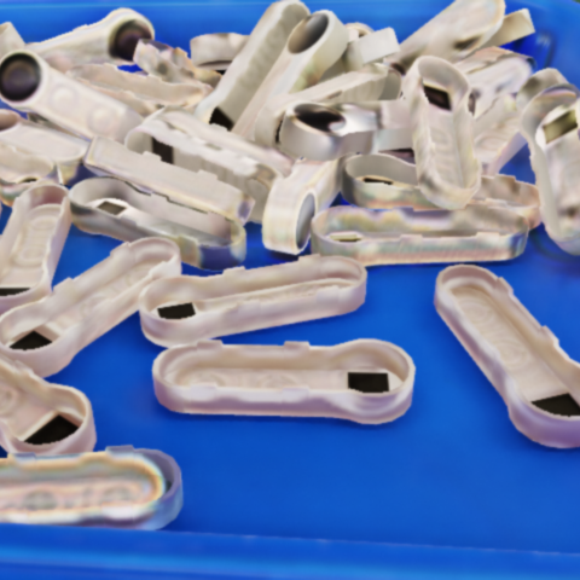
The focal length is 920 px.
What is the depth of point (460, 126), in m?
0.26
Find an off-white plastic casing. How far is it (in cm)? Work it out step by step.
Pixel: (365, 244)
Opposite edges: (310, 237), (528, 232)
Apparent span = sqrt((528 - 310)**2 + (237 - 232)**2) = 218 px
True span ~ 5.4 cm
Distance from the camera = focal length * true span / apparent span = 920 * 5.4 / 218 = 22.8 cm
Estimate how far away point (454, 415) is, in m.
0.19
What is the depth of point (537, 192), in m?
0.25
